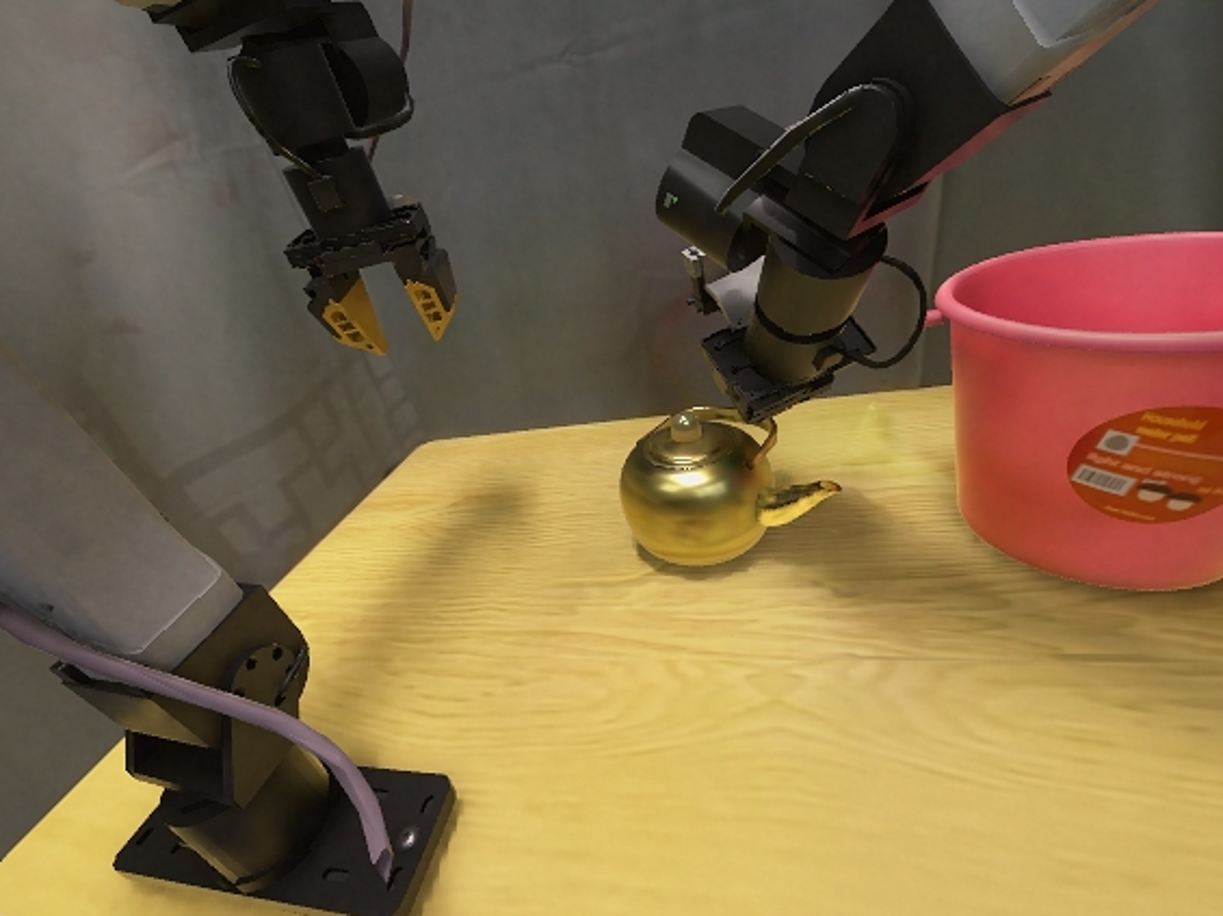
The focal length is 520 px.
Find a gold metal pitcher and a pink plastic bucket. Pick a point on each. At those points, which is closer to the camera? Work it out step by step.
Gold metal pitcher: pixel (676, 529), depth: about 40.3 cm
Pink plastic bucket: pixel (1063, 358), depth: about 28.1 cm
Comparison: 28.1 < 40.3
Closer to the camera: pink plastic bucket
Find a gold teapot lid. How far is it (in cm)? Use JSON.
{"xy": [665, 449], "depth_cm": 42.4}
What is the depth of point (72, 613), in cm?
20.6
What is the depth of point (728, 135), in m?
0.274
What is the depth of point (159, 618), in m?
0.227
